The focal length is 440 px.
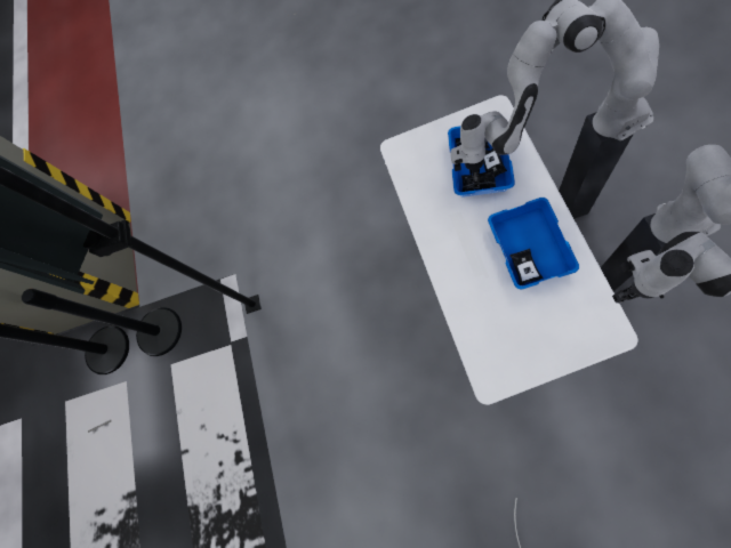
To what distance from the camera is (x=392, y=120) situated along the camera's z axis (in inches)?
119.54

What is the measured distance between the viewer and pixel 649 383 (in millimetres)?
2258

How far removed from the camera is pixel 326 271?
2802 mm

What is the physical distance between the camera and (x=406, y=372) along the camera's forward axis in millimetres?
2516

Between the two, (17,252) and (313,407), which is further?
(313,407)

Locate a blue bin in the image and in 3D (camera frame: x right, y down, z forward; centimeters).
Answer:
(551, 243), at (73.0, -11.9, 174.2)

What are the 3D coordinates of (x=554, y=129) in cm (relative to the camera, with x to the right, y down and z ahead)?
(118.5, -90.6, 277.6)

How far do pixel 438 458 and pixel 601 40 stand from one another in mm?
1998

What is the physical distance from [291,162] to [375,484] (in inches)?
83.45

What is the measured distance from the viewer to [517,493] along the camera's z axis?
2229mm

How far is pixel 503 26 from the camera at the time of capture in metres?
3.081

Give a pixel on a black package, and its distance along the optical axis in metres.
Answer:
(524, 274), 1.700 metres

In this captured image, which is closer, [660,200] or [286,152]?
[660,200]

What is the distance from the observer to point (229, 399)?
8.788ft

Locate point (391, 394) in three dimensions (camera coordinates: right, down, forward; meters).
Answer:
(0.145, 0.680, 2.497)

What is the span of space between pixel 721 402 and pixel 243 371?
2.548 meters

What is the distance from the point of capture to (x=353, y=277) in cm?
275.1

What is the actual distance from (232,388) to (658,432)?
2.314 m

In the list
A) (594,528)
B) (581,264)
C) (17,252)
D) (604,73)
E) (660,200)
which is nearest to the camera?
(17,252)
